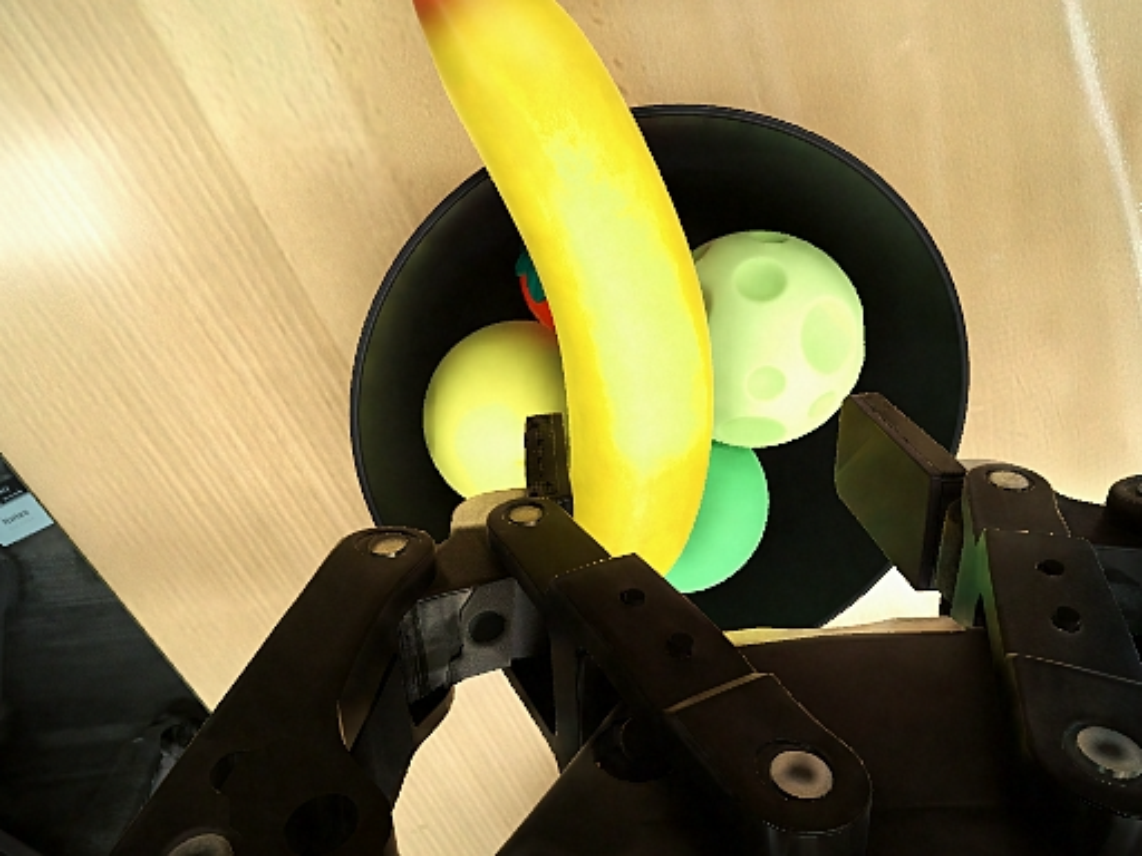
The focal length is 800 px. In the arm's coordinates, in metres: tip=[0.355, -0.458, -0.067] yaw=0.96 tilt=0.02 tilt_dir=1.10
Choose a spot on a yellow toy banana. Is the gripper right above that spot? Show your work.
Yellow toy banana: pixel (610, 297)
Spot straight below the gripper: (670, 401)
Gap right in the image ≈ -0.014 m
Gap up in the image ≈ 0.027 m
Image right, in the arm's axes = (cos(yaw), sin(yaw)) = (cos(0.96), sin(0.96)) = (0.574, 0.819)
Image up, in the arm's axes = (-sin(yaw), cos(yaw)) = (-0.819, 0.574)
Move = gap right × image right + gap up × image up = -0.014 × (0.574, 0.819) + 0.027 × (-0.819, 0.574) = (-0.030, 0.004) m
Target = tip + move = (0.355, -0.458) + (-0.030, 0.004) = (0.325, -0.454) m
Distance to move = √((-0.030)² + 0.004²) = 0.030 m
Lined up (within 0.02 m)? 0.030 ≥ 0.02, so no
